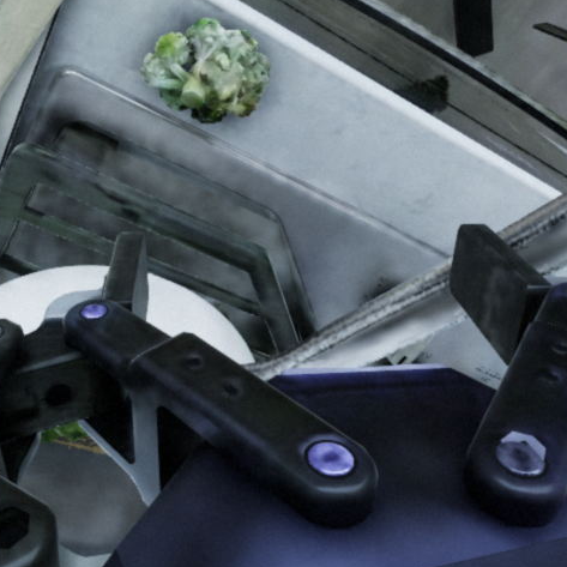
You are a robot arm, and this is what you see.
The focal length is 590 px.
Input: Taking depth into account, what's the distance between pixel (109,150) and the hob grate @ (66,162)?
Output: Going straight from pixel (109,150) to the hob grate @ (66,162) covers 0.034 m.
Input: Is pixel (199,284) nearer the camera than the green vegetable @ (218,92) is?
Output: No.
Input: For my depth test, please say which of pixel (252,120) and the hob grate @ (66,162) is the farther object.
Output: Comparing how far pixel (252,120) and the hob grate @ (66,162) are from the camera, the farther is pixel (252,120).
